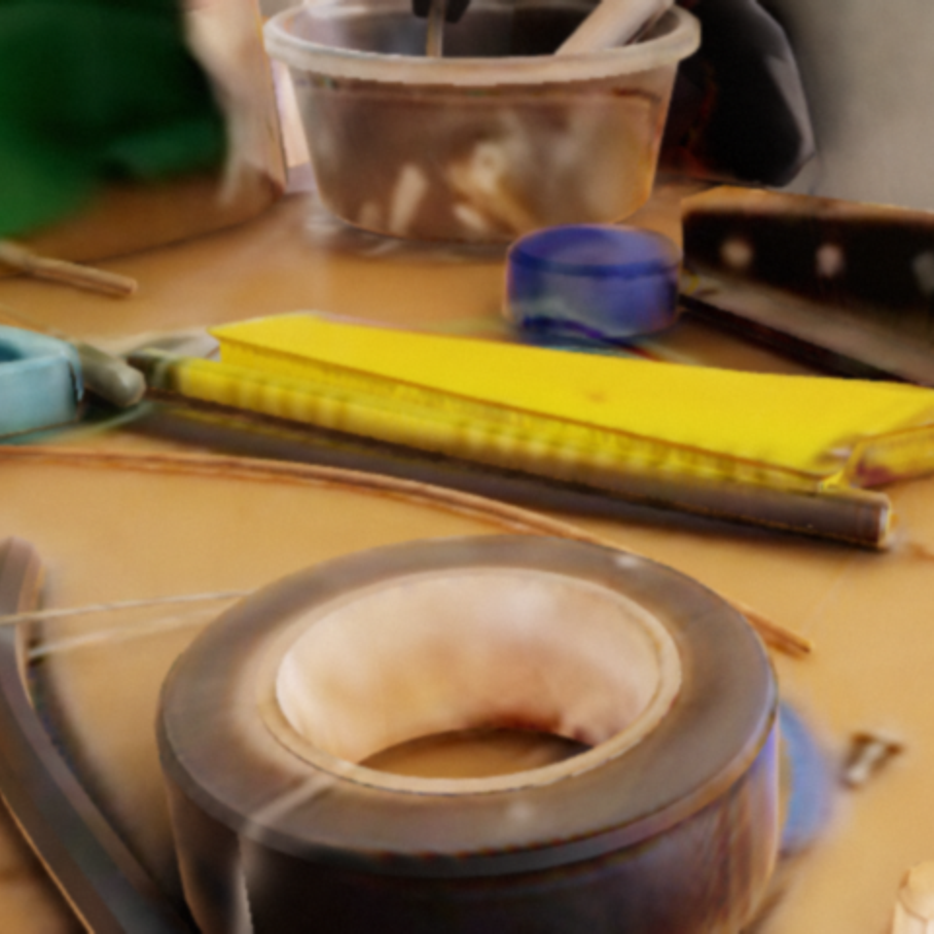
Edge to edge, the blue bottle cap spans 0.035 m.
For the tape roll versus the blue bottle cap, the deeper object is the blue bottle cap.
The photo places the yellow tool handle at a depth of 0.268 m.
